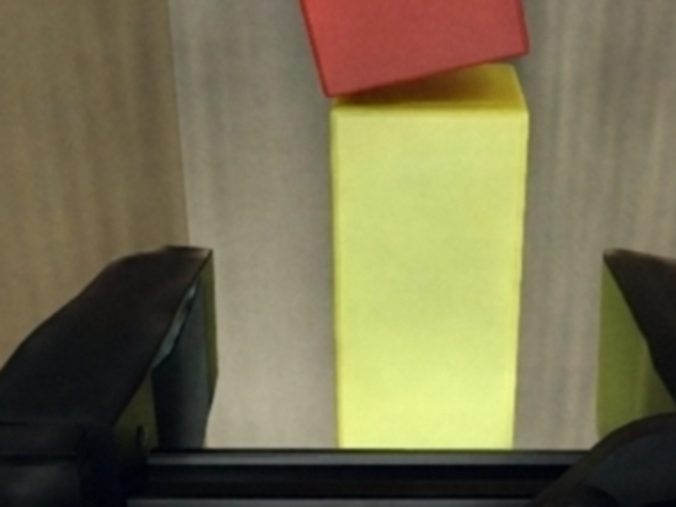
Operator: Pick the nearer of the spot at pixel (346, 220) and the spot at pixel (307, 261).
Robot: The spot at pixel (346, 220) sits closer.
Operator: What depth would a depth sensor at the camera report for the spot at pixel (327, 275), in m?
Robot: 0.200 m, roughly.
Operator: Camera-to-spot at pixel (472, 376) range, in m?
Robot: 0.174 m, roughly.
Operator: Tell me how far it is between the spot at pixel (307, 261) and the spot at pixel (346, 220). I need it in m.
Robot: roughly 0.035 m
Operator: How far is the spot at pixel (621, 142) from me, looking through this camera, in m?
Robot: Approximately 0.187 m.
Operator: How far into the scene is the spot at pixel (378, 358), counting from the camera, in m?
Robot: Maybe 0.174 m.
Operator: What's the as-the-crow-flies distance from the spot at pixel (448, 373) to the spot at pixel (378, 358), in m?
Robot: The distance is about 0.011 m.
